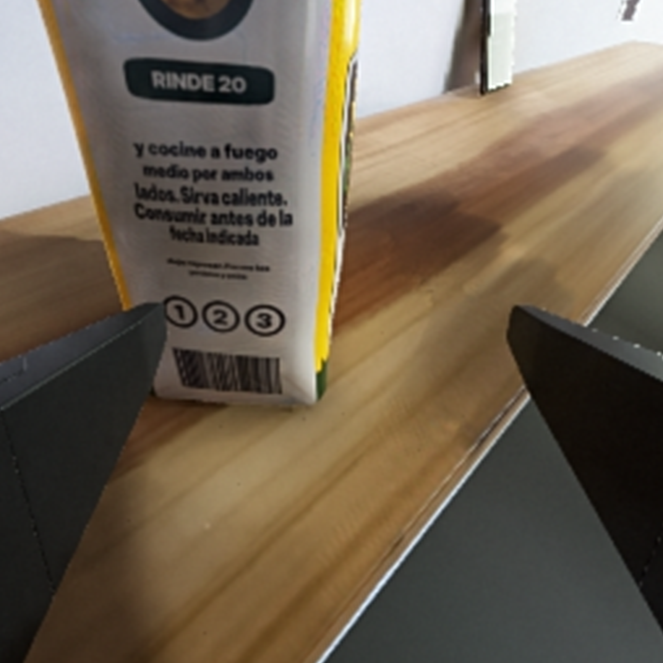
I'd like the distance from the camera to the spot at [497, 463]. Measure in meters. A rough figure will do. I'd say 1.48 meters.
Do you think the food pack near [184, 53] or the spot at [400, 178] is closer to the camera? Pretty sure it's the food pack near [184, 53].
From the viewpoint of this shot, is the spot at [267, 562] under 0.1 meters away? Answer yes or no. no
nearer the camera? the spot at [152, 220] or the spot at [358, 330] That's the spot at [152, 220].
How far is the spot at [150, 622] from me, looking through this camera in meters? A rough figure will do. I'd estimate 0.13 meters.
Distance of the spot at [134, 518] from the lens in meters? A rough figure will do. The camera is 0.15 meters from the spot at [134, 518].
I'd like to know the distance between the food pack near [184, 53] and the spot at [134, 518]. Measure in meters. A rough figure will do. Best guess: 0.13 meters.
